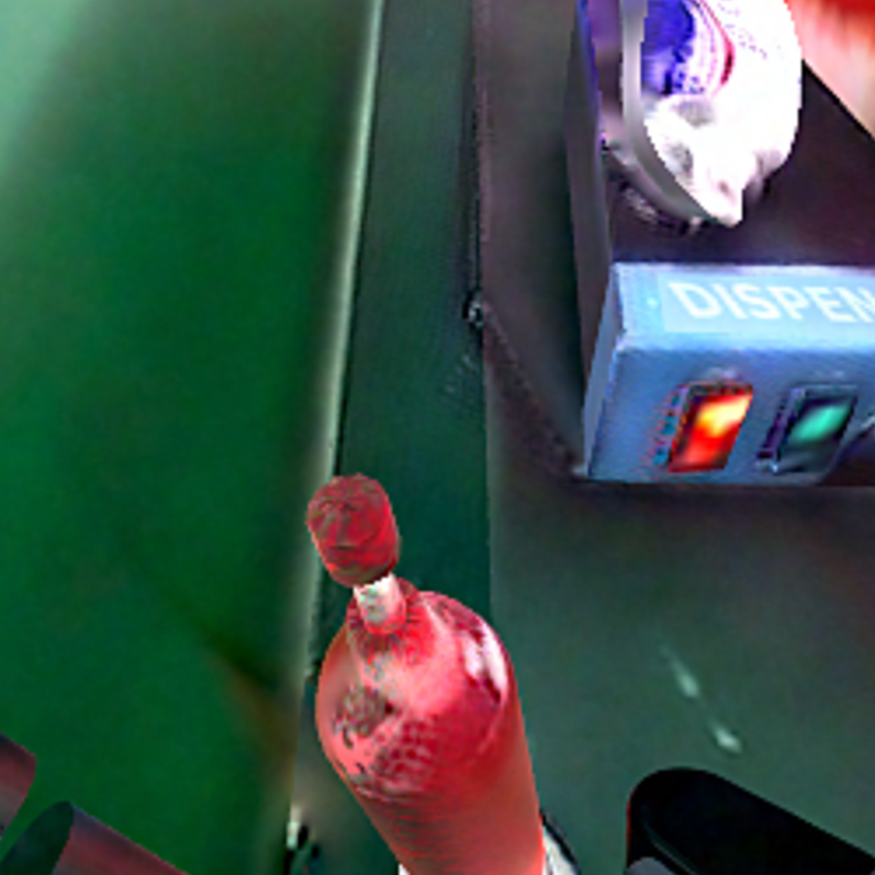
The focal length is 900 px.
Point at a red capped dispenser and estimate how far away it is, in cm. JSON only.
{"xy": [505, 855], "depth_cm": 13.8}
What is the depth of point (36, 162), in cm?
37.3
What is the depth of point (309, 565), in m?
0.250
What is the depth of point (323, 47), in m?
0.431
